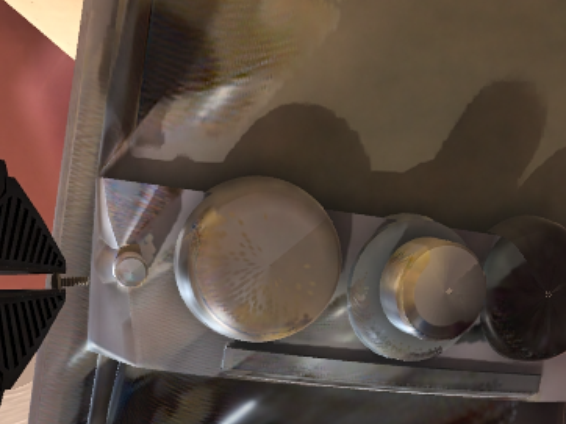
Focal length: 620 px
- Find the distance between the spot at pixel x=402, y=316 and the camera. [centimeters]
= 21.9
- What distance separates the spot at pixel x=88, y=373 from the camera (centimeters)?
= 24.4
- Compute the depth of the spot at pixel x=196, y=63 in camera coordinates. [centimeters]
= 22.7
- Looking at this photo, what's the depth of the spot at pixel x=197, y=197 (centimeters)?
= 22.3
- What's the spatial distance between the spot at pixel x=197, y=197 and the spot at pixel x=88, y=373 (centimeters)?
= 8.6
